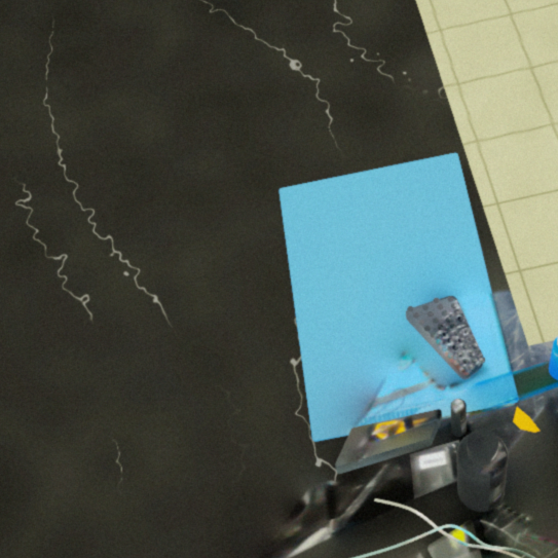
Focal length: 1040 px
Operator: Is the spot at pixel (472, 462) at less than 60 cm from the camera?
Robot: No.
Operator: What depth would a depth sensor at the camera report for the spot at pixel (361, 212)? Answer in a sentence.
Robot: It's roughly 167 cm from the lens.
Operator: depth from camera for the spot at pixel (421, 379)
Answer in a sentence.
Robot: I'd estimate 151 cm.
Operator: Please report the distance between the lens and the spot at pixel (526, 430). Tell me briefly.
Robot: About 145 cm from the camera.
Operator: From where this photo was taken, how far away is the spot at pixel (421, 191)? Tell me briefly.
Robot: Approximately 167 cm.
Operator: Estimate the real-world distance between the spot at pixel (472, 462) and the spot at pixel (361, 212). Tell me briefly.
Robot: About 52 cm.
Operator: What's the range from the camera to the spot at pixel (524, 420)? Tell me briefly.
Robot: Maybe 145 cm.
